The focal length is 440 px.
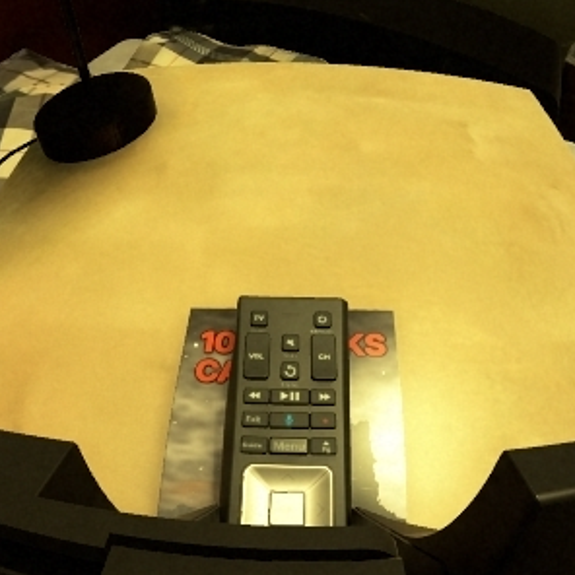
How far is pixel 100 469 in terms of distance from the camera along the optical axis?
0.655ft

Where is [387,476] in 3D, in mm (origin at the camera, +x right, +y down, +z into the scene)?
(43, 80, 170)

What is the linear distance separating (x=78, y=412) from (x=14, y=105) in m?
0.981

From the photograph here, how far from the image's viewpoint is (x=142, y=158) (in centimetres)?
34.7

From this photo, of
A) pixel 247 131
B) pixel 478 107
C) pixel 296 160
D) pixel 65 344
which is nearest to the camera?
pixel 65 344

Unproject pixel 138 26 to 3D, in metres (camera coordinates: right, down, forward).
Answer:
(-0.581, -1.038, 1.448)

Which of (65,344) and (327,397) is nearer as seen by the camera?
(327,397)

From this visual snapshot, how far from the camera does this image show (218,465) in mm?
176

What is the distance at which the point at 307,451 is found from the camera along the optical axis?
0.496ft

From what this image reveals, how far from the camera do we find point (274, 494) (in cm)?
14.3

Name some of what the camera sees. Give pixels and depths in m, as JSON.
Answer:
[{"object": "table lamp", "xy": [61, 123], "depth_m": 0.336}, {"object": "black remote control", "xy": [269, 389], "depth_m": 0.166}]

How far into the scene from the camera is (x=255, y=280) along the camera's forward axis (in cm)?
27.0

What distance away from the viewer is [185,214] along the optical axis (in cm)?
30.5

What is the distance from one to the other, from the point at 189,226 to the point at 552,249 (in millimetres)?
269

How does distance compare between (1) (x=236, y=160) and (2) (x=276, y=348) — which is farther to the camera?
(1) (x=236, y=160)

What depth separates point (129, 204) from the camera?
12.32 inches

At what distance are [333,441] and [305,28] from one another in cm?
191.3

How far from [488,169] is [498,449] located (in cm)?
23.9
